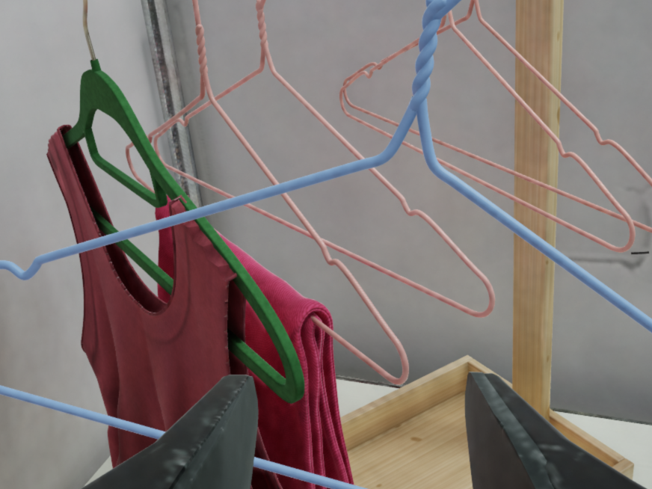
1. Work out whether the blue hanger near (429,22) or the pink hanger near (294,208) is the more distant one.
pink hanger
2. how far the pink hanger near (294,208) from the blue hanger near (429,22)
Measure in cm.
23.8
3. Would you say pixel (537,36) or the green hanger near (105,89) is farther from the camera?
pixel (537,36)
